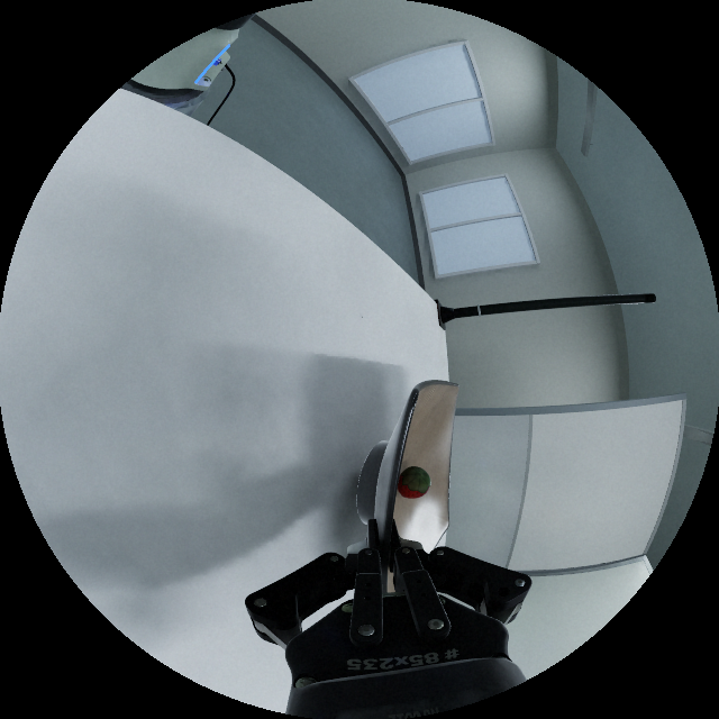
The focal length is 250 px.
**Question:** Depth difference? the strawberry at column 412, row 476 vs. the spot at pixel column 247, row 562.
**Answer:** 96mm.

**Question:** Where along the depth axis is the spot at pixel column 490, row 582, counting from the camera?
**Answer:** 69mm.

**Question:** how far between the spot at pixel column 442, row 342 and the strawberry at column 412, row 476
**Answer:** 489mm.

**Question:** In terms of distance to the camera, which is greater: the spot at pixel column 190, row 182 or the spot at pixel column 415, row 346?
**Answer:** The spot at pixel column 415, row 346.

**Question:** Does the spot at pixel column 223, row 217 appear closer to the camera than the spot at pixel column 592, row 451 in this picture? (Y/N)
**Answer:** Y.

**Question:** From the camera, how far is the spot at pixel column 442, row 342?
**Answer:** 640mm.

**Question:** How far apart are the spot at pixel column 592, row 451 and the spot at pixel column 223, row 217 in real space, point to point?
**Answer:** 1387mm.

